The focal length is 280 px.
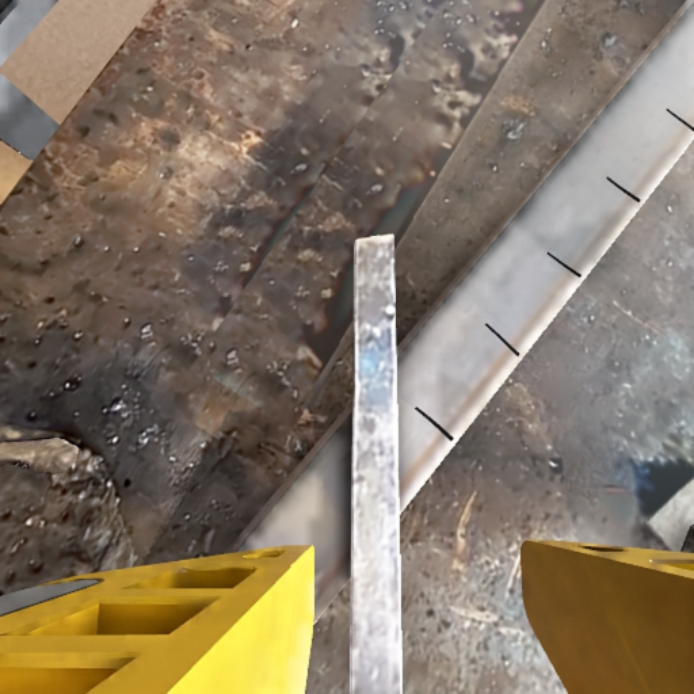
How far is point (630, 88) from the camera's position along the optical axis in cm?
15.2

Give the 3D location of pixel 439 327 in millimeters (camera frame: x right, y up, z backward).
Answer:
(45, 10, -137)

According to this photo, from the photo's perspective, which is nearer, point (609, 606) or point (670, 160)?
point (609, 606)

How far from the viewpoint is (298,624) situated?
4.2 centimetres

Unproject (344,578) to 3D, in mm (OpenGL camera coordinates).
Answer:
(-1, -103, -125)

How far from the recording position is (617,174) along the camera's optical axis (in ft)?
0.48

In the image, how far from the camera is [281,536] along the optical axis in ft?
0.42

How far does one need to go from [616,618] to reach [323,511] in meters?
0.11

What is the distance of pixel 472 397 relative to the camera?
5.28 inches

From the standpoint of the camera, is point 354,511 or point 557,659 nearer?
point 557,659

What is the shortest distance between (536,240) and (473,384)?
0.08 m

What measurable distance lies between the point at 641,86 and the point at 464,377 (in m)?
0.19

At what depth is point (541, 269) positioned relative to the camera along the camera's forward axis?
14.1 cm

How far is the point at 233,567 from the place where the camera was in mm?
38

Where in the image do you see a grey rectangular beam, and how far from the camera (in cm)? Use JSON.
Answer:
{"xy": [504, 281], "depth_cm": 14.0}

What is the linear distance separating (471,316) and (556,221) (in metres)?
0.07

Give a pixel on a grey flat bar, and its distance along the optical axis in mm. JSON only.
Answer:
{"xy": [381, 458], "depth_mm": 123}

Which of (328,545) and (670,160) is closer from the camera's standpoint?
(328,545)

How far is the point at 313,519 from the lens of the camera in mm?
128
